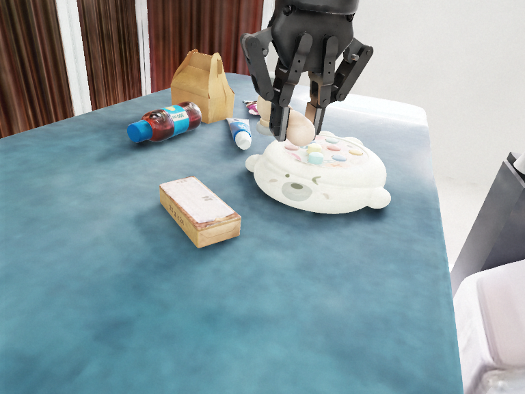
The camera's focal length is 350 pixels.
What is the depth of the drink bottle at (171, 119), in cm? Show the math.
Actual size ≈ 5.2 cm
Opposite edges: (167, 107), (177, 134)
Size in pixels = √((177 - 167)² + (134 - 107)²) = 29 px
Distance = focal length × actual size / size in pixels = 350 × 5.2 / 29 = 62.8 cm
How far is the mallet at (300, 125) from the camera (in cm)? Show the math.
Actual size ≈ 2.7 cm
Opposite edges: (287, 125), (314, 126)
Size in pixels = √((314 - 287)² + (126 - 125)²) = 27 px
Distance = focal length × actual size / size in pixels = 350 × 2.7 / 27 = 35.0 cm
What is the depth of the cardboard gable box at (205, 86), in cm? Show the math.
Actual size ≈ 13.6 cm
Opposite edges: (170, 86), (229, 86)
Size in pixels = 229 - 170 = 59 px
Distance = focal length × actual size / size in pixels = 350 × 13.6 / 59 = 80.7 cm
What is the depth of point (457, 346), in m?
0.311
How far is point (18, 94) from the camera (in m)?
0.841
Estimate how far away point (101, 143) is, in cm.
61.7
